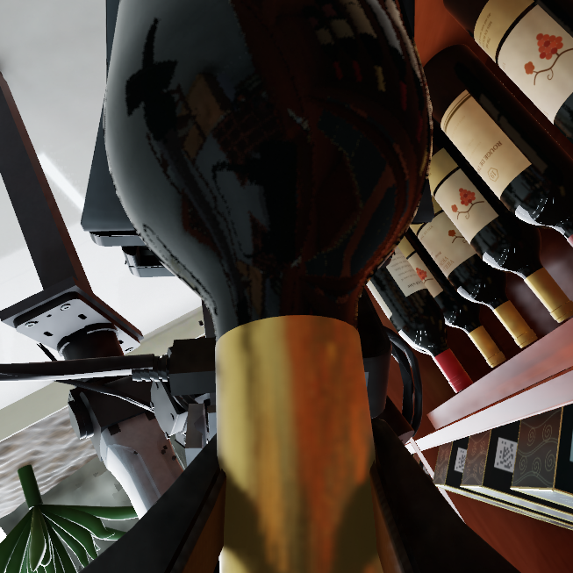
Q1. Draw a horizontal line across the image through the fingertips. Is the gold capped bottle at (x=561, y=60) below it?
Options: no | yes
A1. no

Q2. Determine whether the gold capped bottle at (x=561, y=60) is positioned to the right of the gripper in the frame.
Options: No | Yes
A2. Yes

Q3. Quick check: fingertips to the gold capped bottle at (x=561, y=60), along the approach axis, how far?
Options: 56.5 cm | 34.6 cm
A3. 34.6 cm

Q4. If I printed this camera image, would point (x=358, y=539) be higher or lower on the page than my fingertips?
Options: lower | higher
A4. lower

